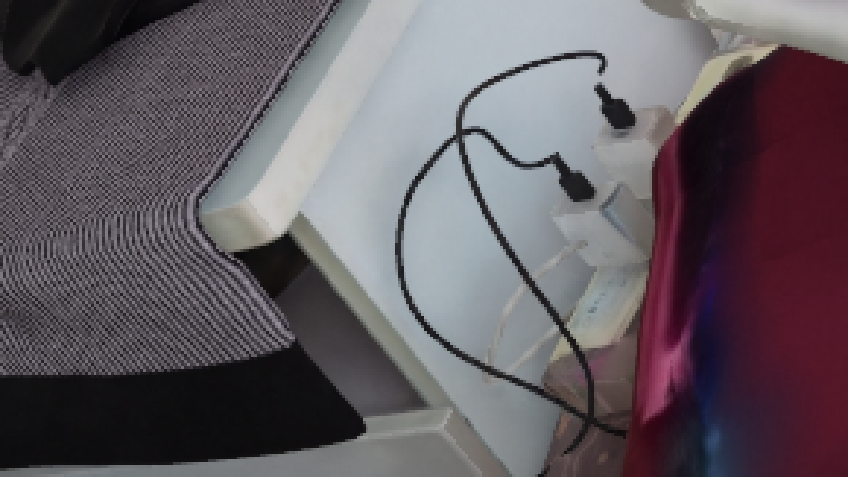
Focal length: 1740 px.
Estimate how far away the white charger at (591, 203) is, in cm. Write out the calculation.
True span ≈ 6.8 cm
Edges: (554, 155), (635, 262)
Span in pixels = √((635 - 554)² + (262 - 155)²) = 134 px
Depth = focal length · true span / span in pixels = 1740 · 6.8 / 134 = 88.3 cm
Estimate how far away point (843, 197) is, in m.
0.664
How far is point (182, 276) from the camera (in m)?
0.781
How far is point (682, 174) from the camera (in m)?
0.754
